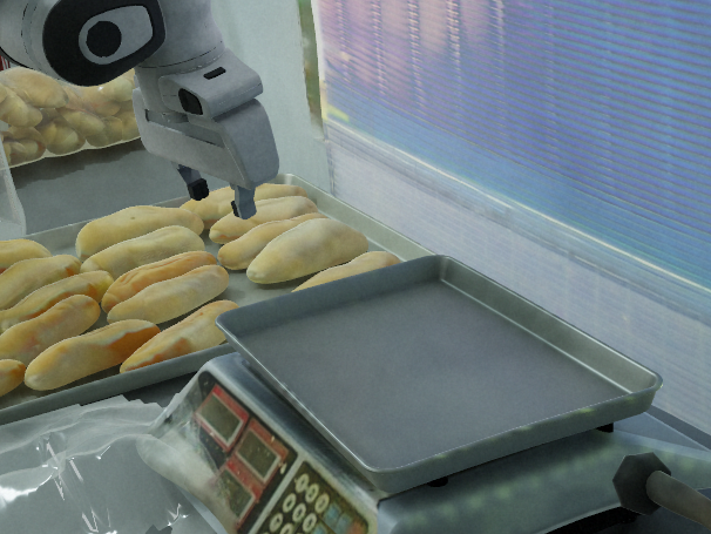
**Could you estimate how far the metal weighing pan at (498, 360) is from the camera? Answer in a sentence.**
The camera sees the metal weighing pan at (498, 360) at a depth of 1.19 m.

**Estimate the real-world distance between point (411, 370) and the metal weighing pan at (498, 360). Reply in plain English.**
Straight-line distance, point (411, 370) to the metal weighing pan at (498, 360): 0.07 m.

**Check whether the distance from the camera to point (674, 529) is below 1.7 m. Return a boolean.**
True

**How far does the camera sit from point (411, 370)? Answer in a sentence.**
Seen from the camera, point (411, 370) lies at a depth of 1.19 m.

